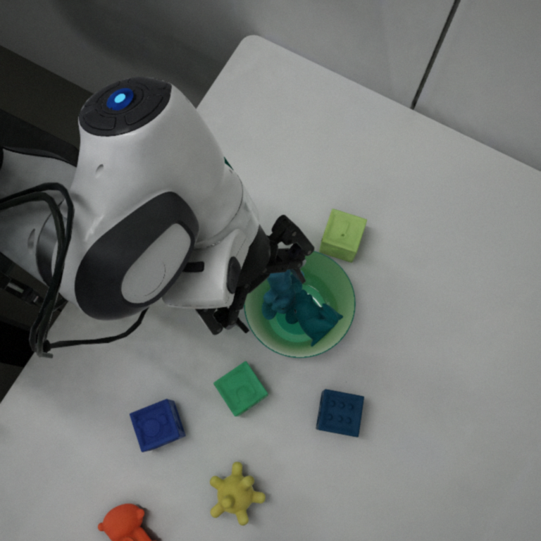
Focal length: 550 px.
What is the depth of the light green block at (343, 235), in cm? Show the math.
Physical size ≈ 5.4 cm
Endpoints: (324, 229), (360, 241)
Apparent size = √((360 − 324)² + (241 − 229)²) = 38 px
Depth = focal length × physical size ÷ apparent size = 550 × 5.4 ÷ 38 = 78.2 cm
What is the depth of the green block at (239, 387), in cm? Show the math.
Physical size ≈ 5.6 cm
Endpoints: (229, 372), (252, 406)
Apparent size = √((252 − 229)² + (406 − 372)²) = 41 px
Depth = focal length × physical size ÷ apparent size = 550 × 5.6 ÷ 41 = 75.1 cm
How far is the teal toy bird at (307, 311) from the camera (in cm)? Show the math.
Physical size ≈ 6.8 cm
Endpoints: (295, 299), (328, 332)
Apparent size = √((328 − 295)² + (332 − 299)²) = 47 px
Depth = focal length × physical size ÷ apparent size = 550 × 6.8 ÷ 47 = 79.6 cm
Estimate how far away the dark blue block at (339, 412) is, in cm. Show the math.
Physical size ≈ 5.8 cm
Endpoints: (319, 409), (361, 416)
Apparent size = √((361 − 319)² + (416 − 409)²) = 43 px
Depth = focal length × physical size ÷ apparent size = 550 × 5.8 ÷ 43 = 74.2 cm
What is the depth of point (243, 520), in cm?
71.3
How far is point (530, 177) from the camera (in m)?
0.885
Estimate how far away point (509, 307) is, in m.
0.830
